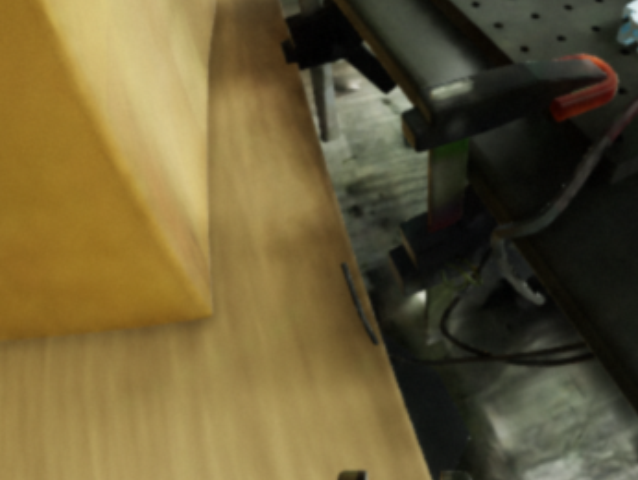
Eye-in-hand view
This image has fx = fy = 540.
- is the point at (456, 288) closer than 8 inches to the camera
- No.
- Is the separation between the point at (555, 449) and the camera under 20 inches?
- No.
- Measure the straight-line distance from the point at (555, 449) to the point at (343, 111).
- 38.9 inches.
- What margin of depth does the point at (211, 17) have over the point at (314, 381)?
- 7.9 inches.
